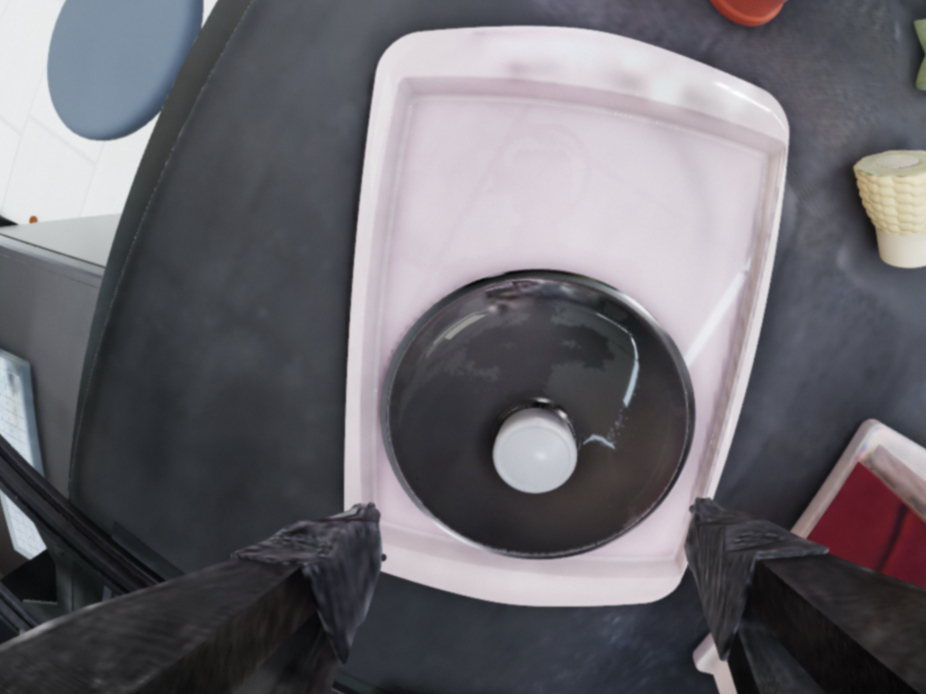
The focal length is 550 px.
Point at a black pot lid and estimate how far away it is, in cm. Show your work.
Position in the image: (526, 385)
Edges: (380, 413), (695, 413)
Size in the image = 695 - 380 = 315 px
Physical size ~ 11.8 cm
Distance from the camera = focal length * physical size / size in the image = 550 * 11.8 / 315 = 20.6 cm
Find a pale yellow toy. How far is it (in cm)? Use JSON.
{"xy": [915, 184], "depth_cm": 15.6}
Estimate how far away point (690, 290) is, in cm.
19.9
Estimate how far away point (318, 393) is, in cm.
21.0
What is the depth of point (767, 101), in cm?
17.4
